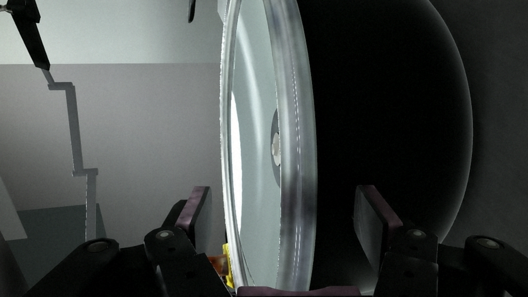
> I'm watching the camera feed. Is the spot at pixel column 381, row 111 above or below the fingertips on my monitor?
above
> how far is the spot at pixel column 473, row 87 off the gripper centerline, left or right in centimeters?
right: 10.7 centimetres
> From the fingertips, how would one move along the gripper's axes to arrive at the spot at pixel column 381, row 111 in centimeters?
right: 4.4 centimetres, up: 3.7 centimetres, forward: 1.2 centimetres
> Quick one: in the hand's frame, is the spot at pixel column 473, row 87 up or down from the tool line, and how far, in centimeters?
up: 4.3 centimetres
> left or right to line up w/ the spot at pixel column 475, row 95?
right
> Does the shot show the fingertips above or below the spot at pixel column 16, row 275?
above
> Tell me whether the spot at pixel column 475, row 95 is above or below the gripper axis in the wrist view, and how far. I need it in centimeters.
up: 3.9 centimetres
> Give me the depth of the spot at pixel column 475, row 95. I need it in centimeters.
19.7 centimetres
